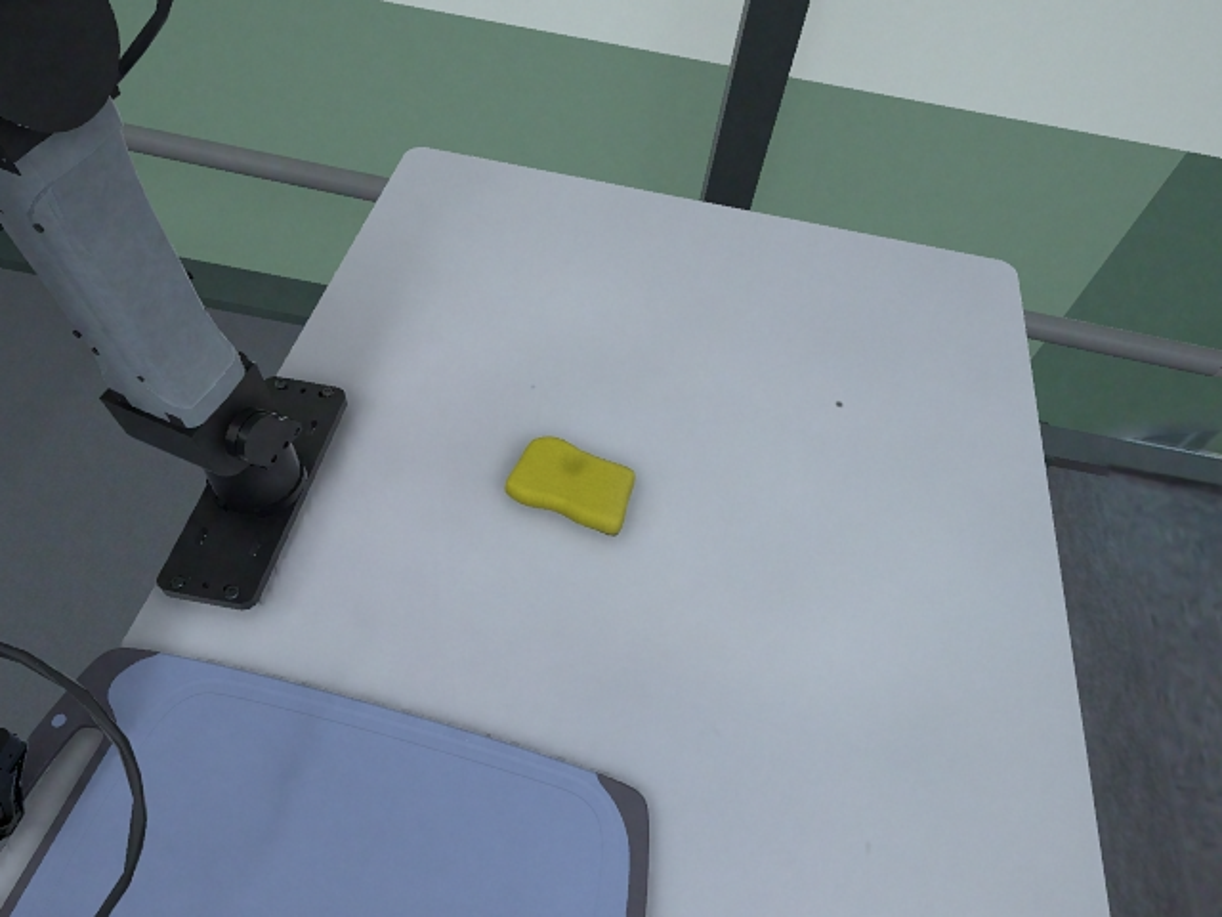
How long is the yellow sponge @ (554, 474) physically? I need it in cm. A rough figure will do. 9 centimeters
